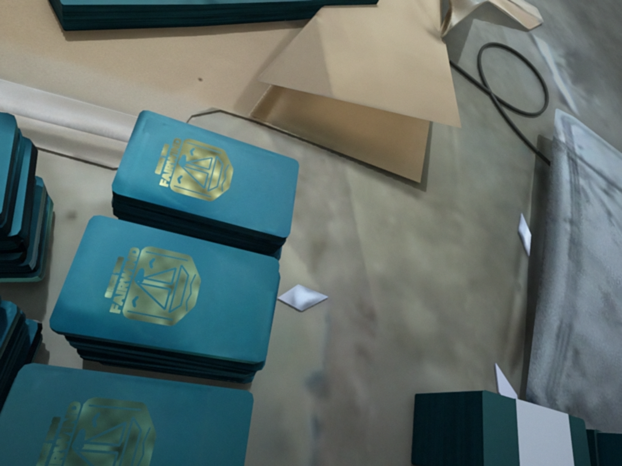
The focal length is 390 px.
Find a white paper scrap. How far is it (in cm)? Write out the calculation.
Location: (298, 295)
Edges: (297, 309), (307, 287)
Span in the image = √((307 − 297)² + (309 − 287)²) = 24 px
Actual span ≈ 1.7 cm
Depth = focal length × actual span / span in the image = 390 × 1.7 / 24 = 27.6 cm
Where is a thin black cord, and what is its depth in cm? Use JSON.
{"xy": [492, 95], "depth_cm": 47.5}
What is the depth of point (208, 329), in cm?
17.1
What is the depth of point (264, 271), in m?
0.191
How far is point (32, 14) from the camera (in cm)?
27.8
